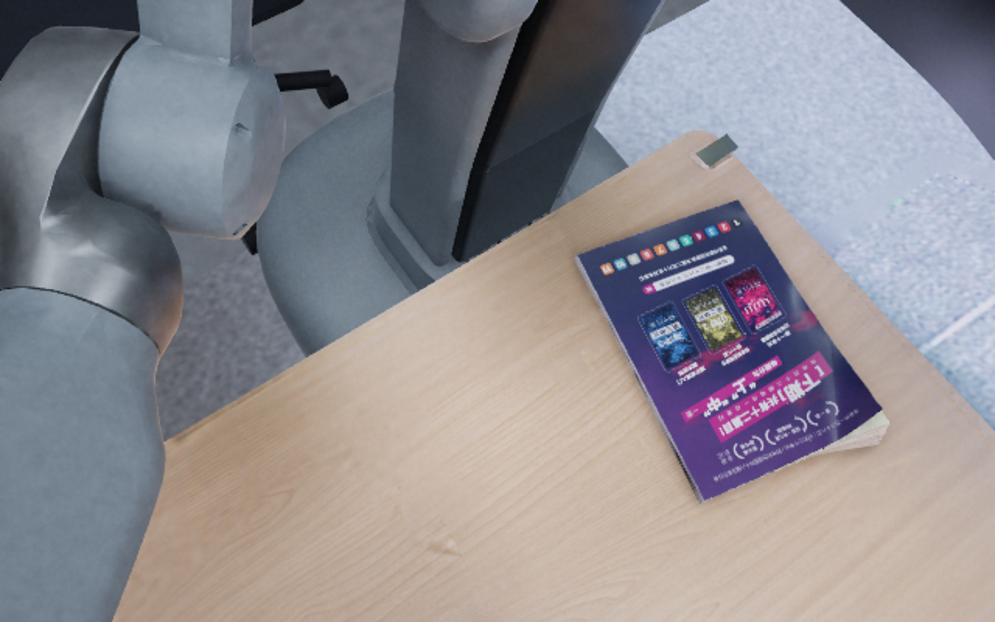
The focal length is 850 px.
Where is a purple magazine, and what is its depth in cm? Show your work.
Location: (703, 378)
Edges: (670, 222), (794, 463)
Size in pixels = √((794 - 670)² + (463 - 222)²) = 271 px
True size ≈ 26.0 cm
Distance = focal length × true size / size in pixels = 850 × 26.0 / 271 = 81.5 cm
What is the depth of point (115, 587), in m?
0.324
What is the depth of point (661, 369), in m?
0.791
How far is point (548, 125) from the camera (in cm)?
84.3
